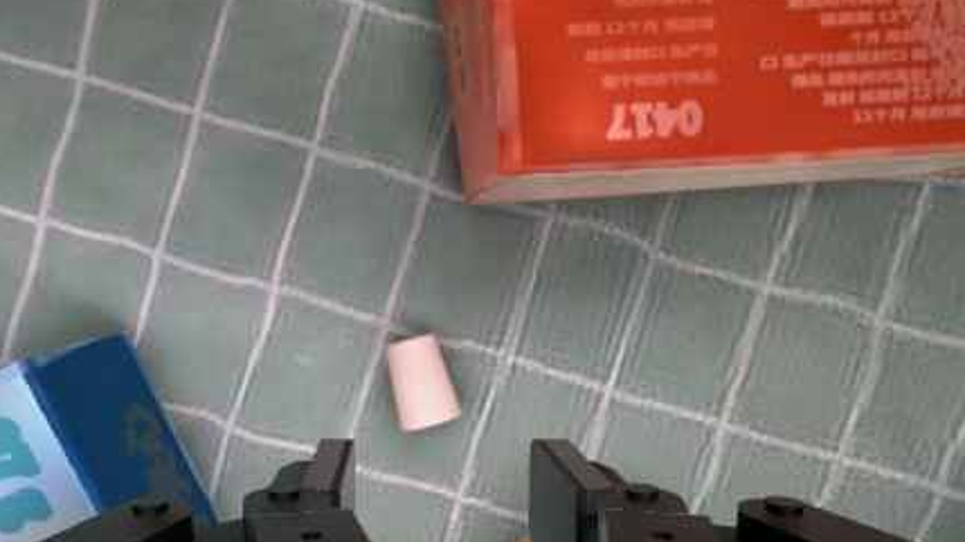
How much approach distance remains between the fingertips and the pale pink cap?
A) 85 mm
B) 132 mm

A)

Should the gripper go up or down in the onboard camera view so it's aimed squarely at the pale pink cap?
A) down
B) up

B)

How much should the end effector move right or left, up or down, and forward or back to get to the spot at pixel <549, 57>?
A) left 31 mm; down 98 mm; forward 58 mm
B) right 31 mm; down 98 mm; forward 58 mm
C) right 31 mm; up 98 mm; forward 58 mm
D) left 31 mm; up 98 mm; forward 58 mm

C)

